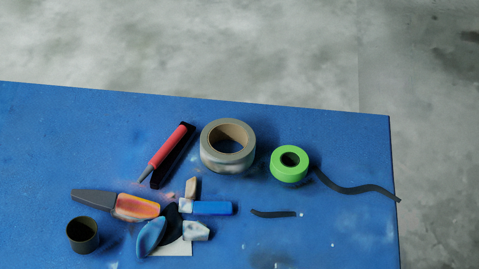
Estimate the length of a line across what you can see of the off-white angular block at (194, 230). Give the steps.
Physical span ≈ 4.7 cm
Edges: (182, 230), (209, 230)
Span in the image = 209 − 182 = 27 px
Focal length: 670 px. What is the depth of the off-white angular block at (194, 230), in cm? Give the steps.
Distance = focal length × physical span / span in the image = 670 × 4.7 / 27 = 116.6 cm
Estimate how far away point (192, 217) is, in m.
1.196
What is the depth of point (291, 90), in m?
2.441
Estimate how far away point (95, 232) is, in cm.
117.2
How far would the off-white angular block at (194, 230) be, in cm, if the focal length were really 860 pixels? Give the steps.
Distance = focal length × physical span / span in the image = 860 × 4.7 / 27 = 149.7 cm
